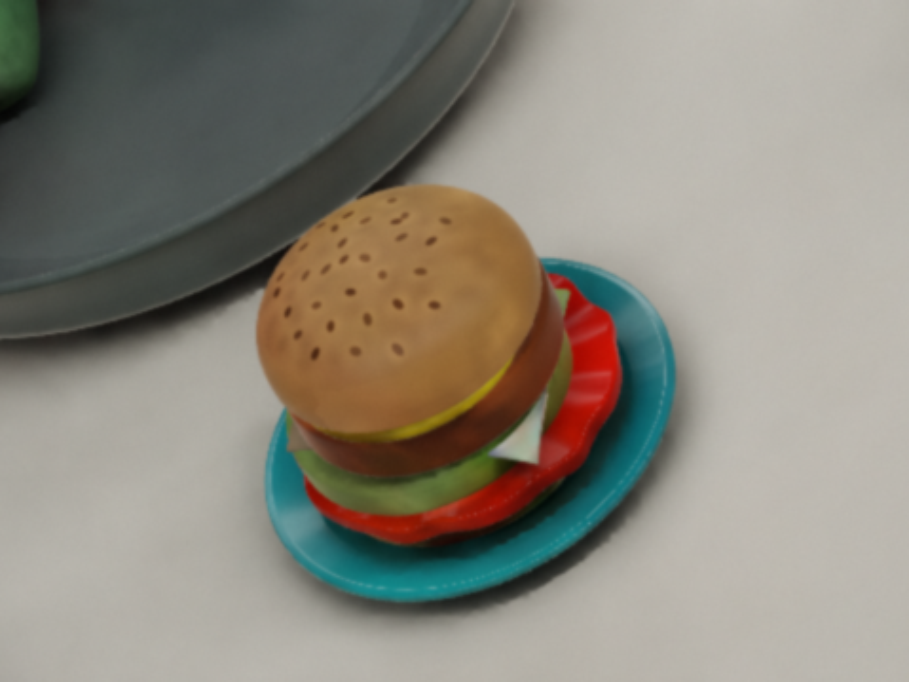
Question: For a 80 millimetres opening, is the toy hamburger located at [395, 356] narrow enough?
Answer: Yes.

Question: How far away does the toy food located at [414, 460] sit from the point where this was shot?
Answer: Roughly 711 millimetres.

